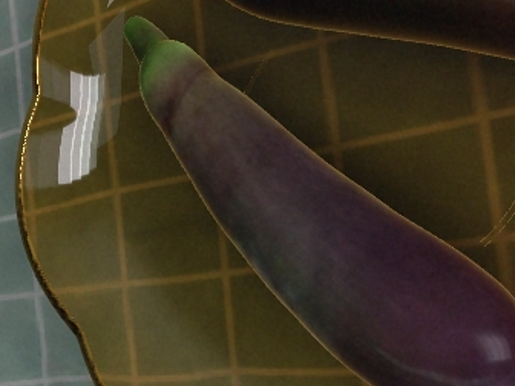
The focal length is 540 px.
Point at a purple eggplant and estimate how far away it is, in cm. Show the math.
Location: (308, 255)
Edge pixels: (269, 289), (351, 181)
Apparent size = √((351 - 269)² + (289 - 181)²) = 136 px
Actual size ≈ 3.9 cm
Distance from the camera = focal length × actual size / apparent size = 540 × 3.9 / 136 = 15.5 cm
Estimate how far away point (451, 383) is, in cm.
12.7
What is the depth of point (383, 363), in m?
0.134
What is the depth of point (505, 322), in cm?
12.9
